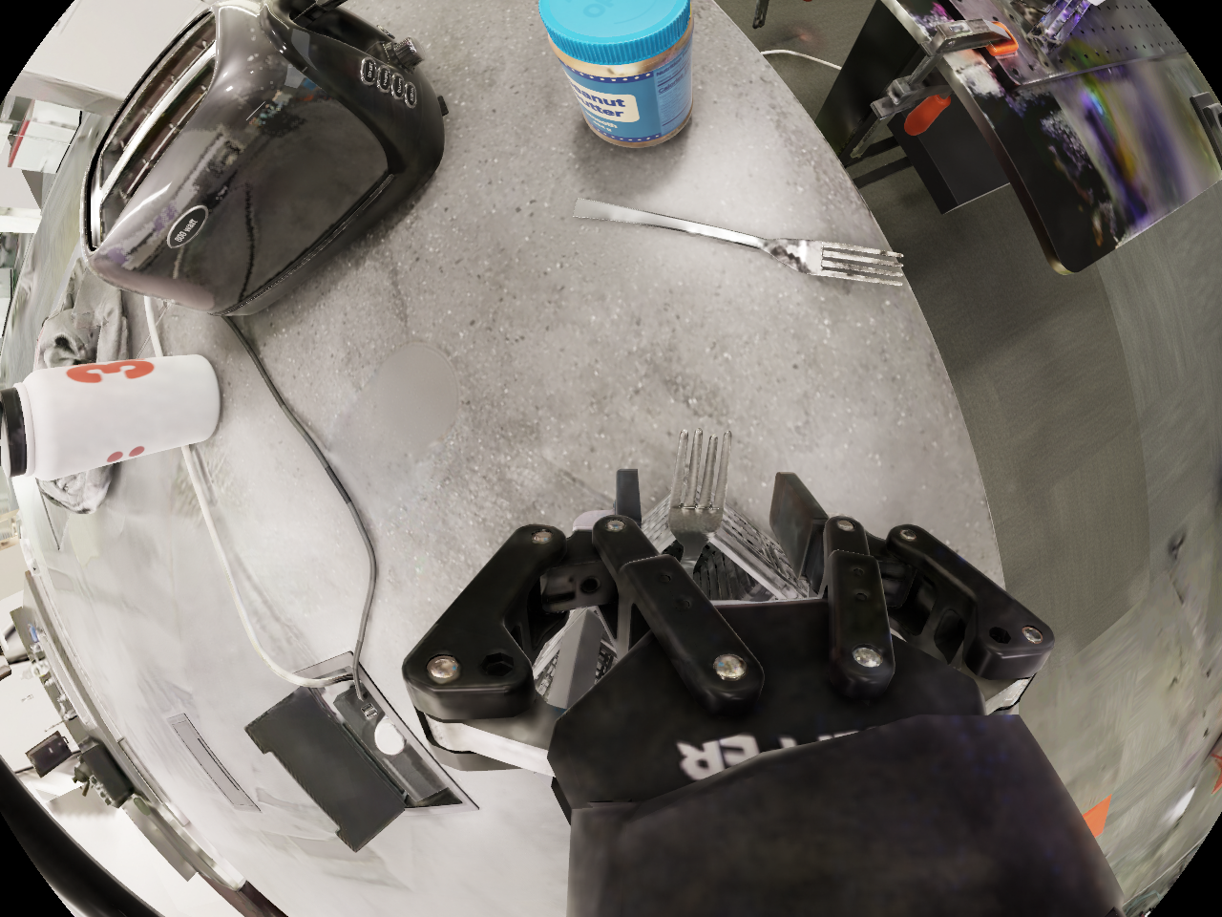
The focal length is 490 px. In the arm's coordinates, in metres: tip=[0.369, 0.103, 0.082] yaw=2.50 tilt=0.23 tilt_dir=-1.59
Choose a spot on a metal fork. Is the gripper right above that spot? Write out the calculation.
Metal fork: at (699, 529)
Where the gripper would land: (696, 433)
Offset right in the image: about 0.000 m
Offset up in the image: about -0.018 m
Image right, in the arm's axes = (cos(yaw), sin(yaw)) = (cos(2.50), sin(2.50)) = (-0.801, 0.598)
Image up, in the arm's axes = (-sin(yaw), cos(yaw)) = (-0.598, -0.801)
Move = offset right * image right + offset up * image up = 0.000 * (-0.801, 0.598) + (-0.018) * (-0.598, -0.801) = (0.011, 0.014) m
New position = tip + move = (0.369, 0.103) + (0.011, 0.014) = (0.380, 0.117) m
Length of the move = sqrt(0.011^2 + 0.014^2) = 0.018 m
Lined up (within 0.02 m)? 0.018 < 0.02, so yes
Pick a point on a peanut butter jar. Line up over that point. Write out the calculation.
Peanut butter jar: at (627, 95)
Where the gripper would land: (696, 433)
Offset right in the image: about -0.040 m
Offset up in the image: about 0.191 m
Image right, in the arm's axes = (cos(yaw), sin(yaw)) = (cos(2.50), sin(2.50)) = (-0.801, 0.598)
Image up, in the arm's axes = (-sin(yaw), cos(yaw)) = (-0.598, -0.801)
Move = offset right * image right + offset up * image up = -0.040 * (-0.801, 0.598) + 0.191 * (-0.598, -0.801) = (-0.082, -0.177) m
New position = tip + move = (0.369, 0.103) + (-0.082, -0.177) = (0.287, -0.074) m
Length of the move = sqrt((-0.082)^2 + (-0.177)^2) = 0.195 m
Lined up already (within 0.02 m)? 0.195 >= 0.02, so no
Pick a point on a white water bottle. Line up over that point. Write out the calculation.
White water bottle: at (108, 417)
Where the gripper would land: (696, 433)
Offset right in the image: about -0.446 m
Offset up in the image: about 0.020 m
Image right, in the arm's axes = (cos(yaw), sin(yaw)) = (cos(2.50), sin(2.50)) = (-0.801, 0.598)
Image up, in the arm's axes = (-sin(yaw), cos(yaw)) = (-0.598, -0.801)
Move = offset right * image right + offset up * image up = -0.446 * (-0.801, 0.598) + 0.020 * (-0.598, -0.801) = (0.345, -0.283) m
New position = tip + move = (0.369, 0.103) + (0.345, -0.283) = (0.714, -0.180) m
Length of the move = sqrt(0.345^2 + (-0.283)^2) = 0.446 m
Lined up already (within 0.02 m)? 0.446 >= 0.02, so no
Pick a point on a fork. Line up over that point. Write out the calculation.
Fork: at (806, 252)
Where the gripper would land: (696, 433)
Offset right in the image: about 0.068 m
Offset up in the image: about 0.122 m
Image right, in the arm's axes = (cos(yaw), sin(yaw)) = (cos(2.50), sin(2.50)) = (-0.801, 0.598)
Image up, in the arm's axes = (-sin(yaw), cos(yaw)) = (-0.598, -0.801)
Move = offset right * image right + offset up * image up = 0.068 * (-0.801, 0.598) + 0.122 * (-0.598, -0.801) = (-0.127, -0.057) m
New position = tip + move = (0.369, 0.103) + (-0.127, -0.057) = (0.242, 0.046) m
Length of the move = sqrt((-0.127)^2 + (-0.057)^2) = 0.139 m
Lined up already (within 0.02 m)? 0.139 >= 0.02, so no
